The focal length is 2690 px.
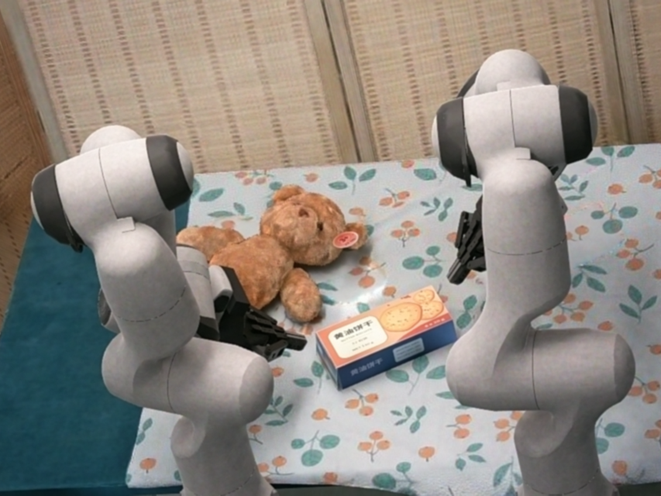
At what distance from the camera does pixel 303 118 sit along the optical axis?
490.2 cm

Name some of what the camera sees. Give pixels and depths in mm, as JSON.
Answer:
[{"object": "brown teddy bear", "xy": [311, 231], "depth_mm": 4323}]

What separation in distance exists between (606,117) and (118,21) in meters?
0.86

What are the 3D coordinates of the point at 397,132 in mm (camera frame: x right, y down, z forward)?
(122, -212, 4908)

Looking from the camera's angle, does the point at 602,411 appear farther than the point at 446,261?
No

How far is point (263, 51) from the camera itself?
4.78m

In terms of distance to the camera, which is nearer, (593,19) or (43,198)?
(43,198)

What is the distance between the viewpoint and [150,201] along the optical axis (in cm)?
354.3

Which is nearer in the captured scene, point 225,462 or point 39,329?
point 225,462

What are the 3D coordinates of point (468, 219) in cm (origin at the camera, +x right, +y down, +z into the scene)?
(21.4, -4.4, 416.7)

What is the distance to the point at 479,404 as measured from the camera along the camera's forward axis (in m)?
3.63

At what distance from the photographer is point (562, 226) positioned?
353.1cm

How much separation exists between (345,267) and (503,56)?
81.9 centimetres

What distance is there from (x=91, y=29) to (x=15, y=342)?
587 millimetres

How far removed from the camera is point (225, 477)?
12.548 ft

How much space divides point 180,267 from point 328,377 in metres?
0.66

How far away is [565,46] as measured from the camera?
4.58m

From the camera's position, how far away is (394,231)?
14.498 ft
